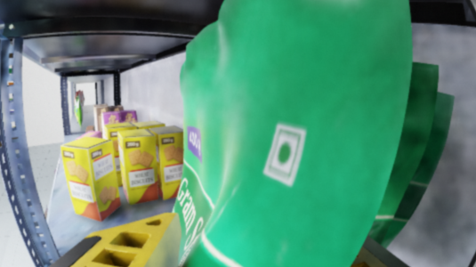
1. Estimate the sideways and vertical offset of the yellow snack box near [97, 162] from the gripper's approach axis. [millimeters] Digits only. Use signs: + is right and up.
-244, -150
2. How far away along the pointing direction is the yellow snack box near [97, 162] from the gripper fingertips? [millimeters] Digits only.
276
